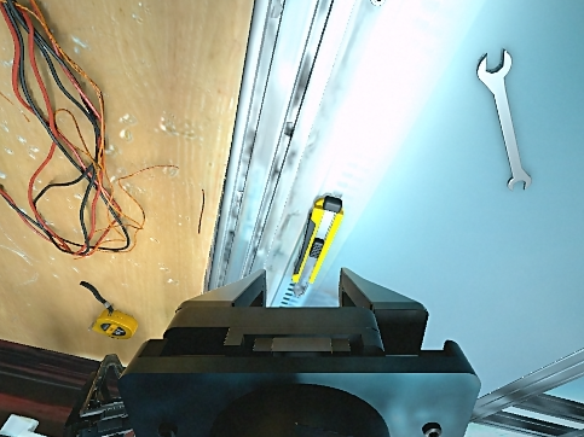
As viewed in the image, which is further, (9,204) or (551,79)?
(9,204)

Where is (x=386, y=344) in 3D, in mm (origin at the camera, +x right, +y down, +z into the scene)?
(36, 48, 112)

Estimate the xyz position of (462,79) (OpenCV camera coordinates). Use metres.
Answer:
(0.123, -0.098, 0.225)

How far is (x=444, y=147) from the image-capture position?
0.845 feet

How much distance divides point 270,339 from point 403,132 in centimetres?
21.6

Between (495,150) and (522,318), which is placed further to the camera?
(522,318)

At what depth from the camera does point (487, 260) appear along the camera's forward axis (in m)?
0.33

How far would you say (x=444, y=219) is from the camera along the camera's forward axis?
0.30m

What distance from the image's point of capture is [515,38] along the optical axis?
0.21m

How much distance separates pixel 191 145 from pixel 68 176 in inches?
5.91

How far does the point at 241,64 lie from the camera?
24.8cm

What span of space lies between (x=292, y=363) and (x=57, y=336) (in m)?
0.69

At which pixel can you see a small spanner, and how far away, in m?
(487, 80), 0.218 m

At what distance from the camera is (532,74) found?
216 millimetres

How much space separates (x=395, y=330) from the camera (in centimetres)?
10.9

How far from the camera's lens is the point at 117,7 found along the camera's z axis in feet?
0.78

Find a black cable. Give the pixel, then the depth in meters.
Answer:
(28,97), 0.281 meters

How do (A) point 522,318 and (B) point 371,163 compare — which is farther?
(A) point 522,318

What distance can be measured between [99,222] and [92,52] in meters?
0.20
